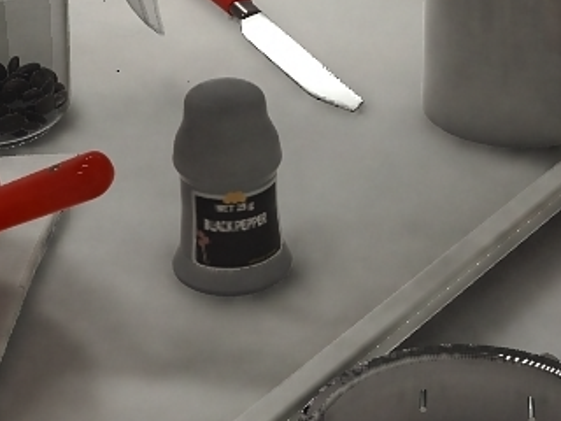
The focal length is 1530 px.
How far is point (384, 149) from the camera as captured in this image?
2.098ft

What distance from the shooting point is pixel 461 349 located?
45.7 cm

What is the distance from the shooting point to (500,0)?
23.85 inches

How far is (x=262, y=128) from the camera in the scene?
1.727 feet

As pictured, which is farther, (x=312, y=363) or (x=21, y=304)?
(x=21, y=304)

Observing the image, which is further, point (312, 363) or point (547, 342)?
point (547, 342)

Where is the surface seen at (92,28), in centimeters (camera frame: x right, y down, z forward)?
(-9.4, -9.0, 75.9)

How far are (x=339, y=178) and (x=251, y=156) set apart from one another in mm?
102

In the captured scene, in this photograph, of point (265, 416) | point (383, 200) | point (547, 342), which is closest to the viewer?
point (265, 416)

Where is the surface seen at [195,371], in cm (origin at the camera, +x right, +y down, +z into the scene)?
(-2.8, 5.3, 50.7)

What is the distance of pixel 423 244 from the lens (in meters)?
0.573

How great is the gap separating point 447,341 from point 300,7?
29.2 cm

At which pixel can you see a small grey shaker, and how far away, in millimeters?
(223, 197), 529 millimeters

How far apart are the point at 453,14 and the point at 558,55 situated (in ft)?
0.148

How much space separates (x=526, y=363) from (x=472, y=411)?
0.084 ft

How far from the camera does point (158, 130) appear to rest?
0.660 meters

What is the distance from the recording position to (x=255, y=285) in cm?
54.5

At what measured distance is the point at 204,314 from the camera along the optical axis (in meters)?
0.536

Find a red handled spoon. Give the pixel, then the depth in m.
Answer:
(46,197), 0.442 m
